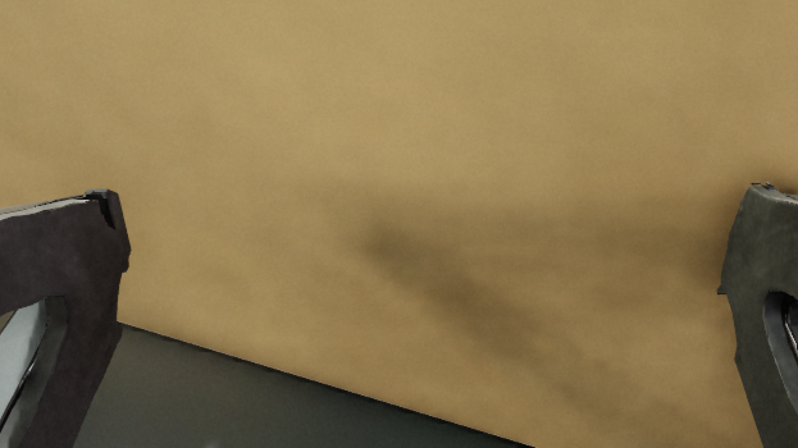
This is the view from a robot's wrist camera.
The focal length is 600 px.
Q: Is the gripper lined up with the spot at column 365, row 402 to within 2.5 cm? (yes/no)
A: no
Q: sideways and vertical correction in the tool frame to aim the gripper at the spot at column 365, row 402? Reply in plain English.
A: In the gripper frame, pointing the fingers straight at the spot at column 365, row 402 calls for a shift of 1.3 cm left and 5.2 cm down.
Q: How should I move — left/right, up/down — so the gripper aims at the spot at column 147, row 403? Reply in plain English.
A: You point straight at the spot at column 147, row 403 after moving 5.5 cm left and 5.1 cm down.
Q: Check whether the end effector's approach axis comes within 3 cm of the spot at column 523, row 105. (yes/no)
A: yes
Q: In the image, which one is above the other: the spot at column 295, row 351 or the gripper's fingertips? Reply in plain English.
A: The gripper's fingertips appear above the spot at column 295, row 351 in the image.
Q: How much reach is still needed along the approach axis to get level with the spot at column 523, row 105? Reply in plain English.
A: In the pointing direction, the distance still to close between the jaws and the spot at column 523, row 105 is 0.7 cm.
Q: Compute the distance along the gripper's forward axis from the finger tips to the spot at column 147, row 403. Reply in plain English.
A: In the pointing direction, the distance still to close between the jaws and the spot at column 147, row 403 is 1.9 cm.
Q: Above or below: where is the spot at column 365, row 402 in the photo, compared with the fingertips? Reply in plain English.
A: In the photo, the spot at column 365, row 402 is below the fingertips.
